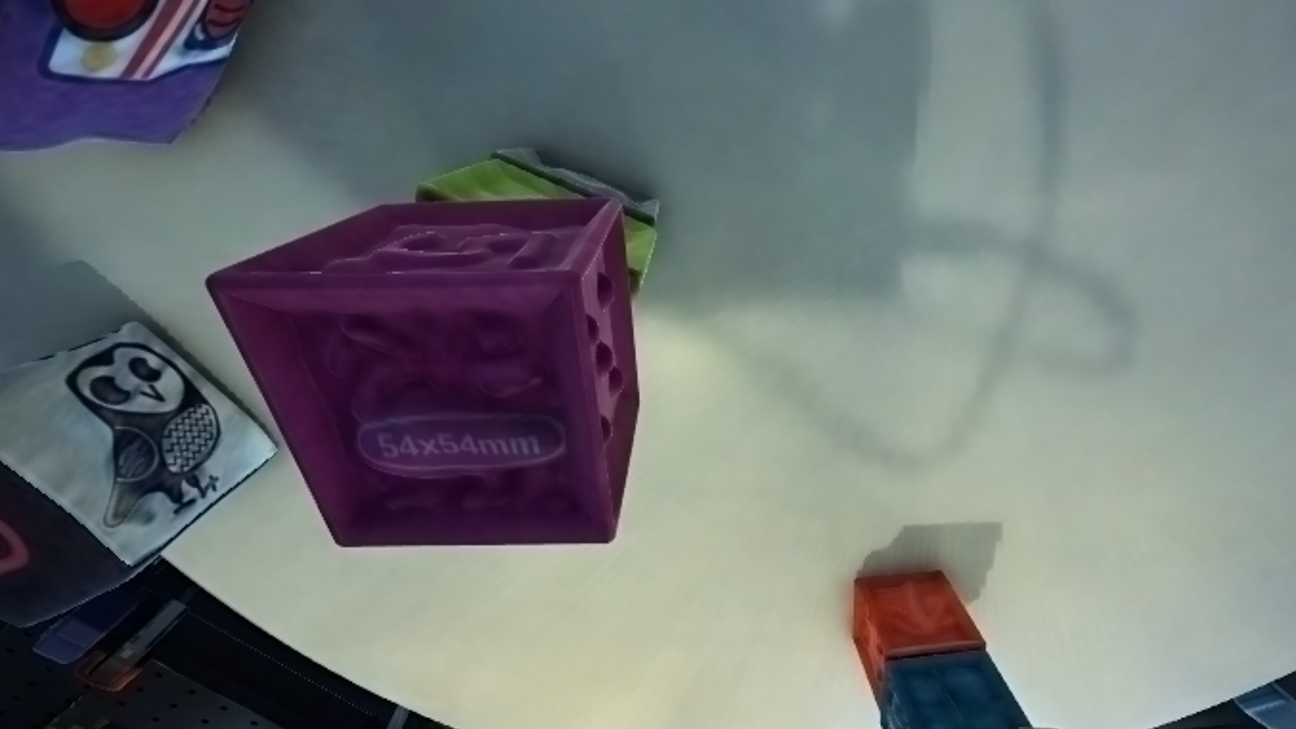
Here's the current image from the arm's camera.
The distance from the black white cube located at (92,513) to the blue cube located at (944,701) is 37 centimeters.
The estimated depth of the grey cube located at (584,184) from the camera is 19 centimeters.
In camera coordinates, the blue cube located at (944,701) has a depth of 26 centimeters.
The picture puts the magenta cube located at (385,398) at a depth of 9 centimeters.
